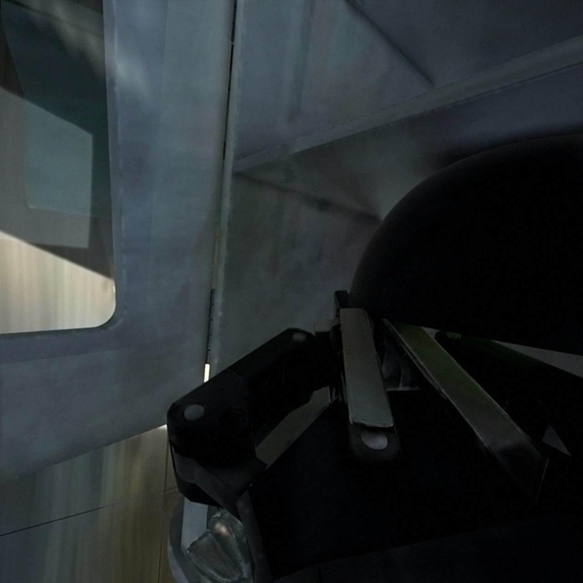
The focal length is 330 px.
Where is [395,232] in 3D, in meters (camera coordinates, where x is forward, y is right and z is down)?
(0.121, 0.038, -0.022)

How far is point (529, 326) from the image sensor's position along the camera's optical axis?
0.261 feet

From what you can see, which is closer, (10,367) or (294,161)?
(10,367)

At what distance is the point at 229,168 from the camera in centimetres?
18.4

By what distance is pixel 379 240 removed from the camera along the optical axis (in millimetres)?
131

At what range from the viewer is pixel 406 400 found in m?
0.092

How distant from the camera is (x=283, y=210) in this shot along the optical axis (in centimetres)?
21.0

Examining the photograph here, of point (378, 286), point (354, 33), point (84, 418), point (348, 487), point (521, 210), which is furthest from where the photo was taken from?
point (354, 33)

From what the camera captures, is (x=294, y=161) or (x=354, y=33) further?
(x=354, y=33)

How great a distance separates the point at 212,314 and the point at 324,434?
0.129m

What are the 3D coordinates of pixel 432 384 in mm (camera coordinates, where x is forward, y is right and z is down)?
(85, 37, 24)

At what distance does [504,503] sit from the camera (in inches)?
2.53

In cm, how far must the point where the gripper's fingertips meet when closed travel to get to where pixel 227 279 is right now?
7.1

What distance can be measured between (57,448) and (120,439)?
0.089 feet

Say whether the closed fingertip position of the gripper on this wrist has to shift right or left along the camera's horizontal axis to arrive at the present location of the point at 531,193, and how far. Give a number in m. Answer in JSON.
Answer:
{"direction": "right", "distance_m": 0.035}

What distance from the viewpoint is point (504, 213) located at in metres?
0.090

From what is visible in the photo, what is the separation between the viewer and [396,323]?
0.112 meters

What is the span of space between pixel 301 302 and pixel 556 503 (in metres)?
0.174

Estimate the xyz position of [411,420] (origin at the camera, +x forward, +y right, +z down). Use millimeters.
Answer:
(84, 31, 33)

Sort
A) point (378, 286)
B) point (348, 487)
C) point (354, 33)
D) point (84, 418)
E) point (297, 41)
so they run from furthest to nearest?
point (354, 33), point (297, 41), point (84, 418), point (378, 286), point (348, 487)

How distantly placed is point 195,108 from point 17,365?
14.5 centimetres

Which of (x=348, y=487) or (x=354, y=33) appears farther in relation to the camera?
(x=354, y=33)

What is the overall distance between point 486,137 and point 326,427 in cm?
11.1

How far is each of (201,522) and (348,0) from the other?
34.4cm

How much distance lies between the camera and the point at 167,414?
83 mm

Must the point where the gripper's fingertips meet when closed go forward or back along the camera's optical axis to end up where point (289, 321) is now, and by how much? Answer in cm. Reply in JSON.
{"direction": "forward", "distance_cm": 5.3}

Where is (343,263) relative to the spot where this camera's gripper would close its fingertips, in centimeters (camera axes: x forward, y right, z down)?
(8.5, 1.0, -3.1)
